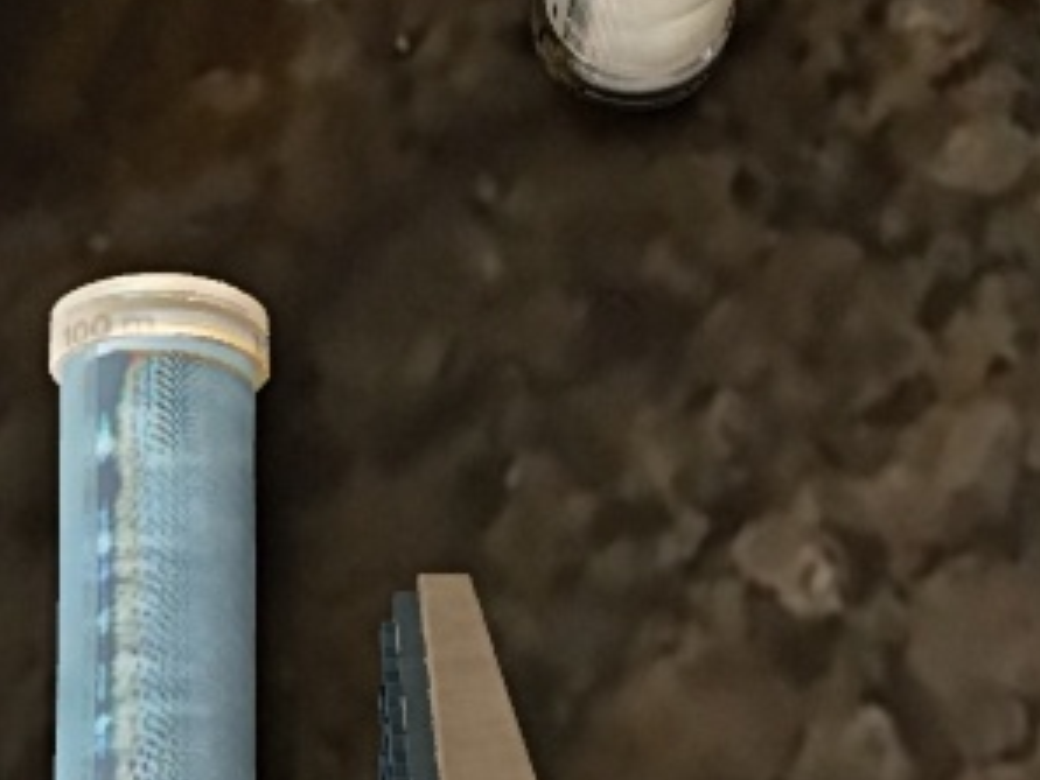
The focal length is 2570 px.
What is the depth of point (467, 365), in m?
0.25
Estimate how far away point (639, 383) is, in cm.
25.1
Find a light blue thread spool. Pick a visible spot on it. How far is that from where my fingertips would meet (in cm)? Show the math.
Where the fingertips would meet: pixel (156, 690), depth ≈ 21.3 cm
Light blue thread spool: pixel (152, 676), depth ≈ 22.0 cm
Ahead = object depth - fingertip depth = 22.0 - 21.3 = 0.7 cm
Right of the fingertips ≈ -0.1 cm
Down from the fingertips ≈ -0.1 cm
Distance = sqrt(ahead^2 + right^2 + down^2) = sqrt(0.7^2 + (-0.1)^2 + (-0.1)^2) = 0.7 cm
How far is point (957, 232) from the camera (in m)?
0.26
